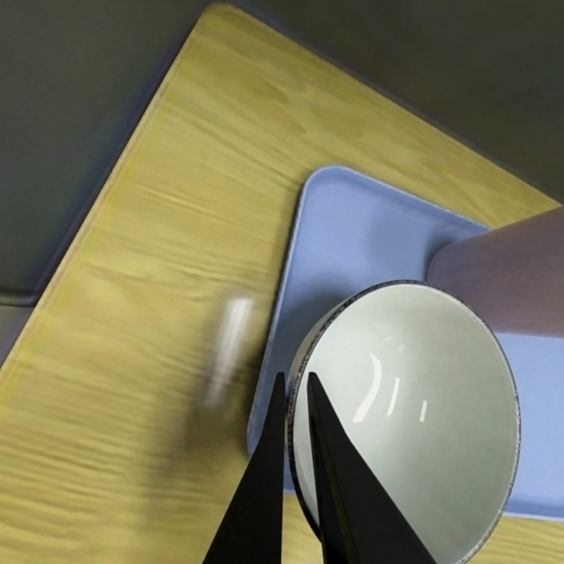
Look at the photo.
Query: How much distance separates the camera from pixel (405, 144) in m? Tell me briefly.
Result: The camera sees pixel (405, 144) at a depth of 0.227 m.
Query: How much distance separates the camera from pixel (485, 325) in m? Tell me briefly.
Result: The camera sees pixel (485, 325) at a depth of 0.129 m.
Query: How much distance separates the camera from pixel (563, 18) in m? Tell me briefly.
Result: The camera sees pixel (563, 18) at a depth of 0.142 m.
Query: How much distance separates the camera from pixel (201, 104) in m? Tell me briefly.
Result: The camera sees pixel (201, 104) at a depth of 0.179 m.
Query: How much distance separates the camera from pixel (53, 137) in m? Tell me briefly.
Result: The camera sees pixel (53, 137) at a depth of 0.107 m.
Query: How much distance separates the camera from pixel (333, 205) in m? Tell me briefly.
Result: The camera sees pixel (333, 205) at a depth of 0.192 m.
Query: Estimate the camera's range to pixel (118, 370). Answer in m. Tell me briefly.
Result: Measured from the camera, pixel (118, 370) is 0.142 m away.
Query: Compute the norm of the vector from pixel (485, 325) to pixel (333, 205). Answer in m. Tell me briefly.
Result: Pixel (485, 325) and pixel (333, 205) sit about 0.125 m from each other.
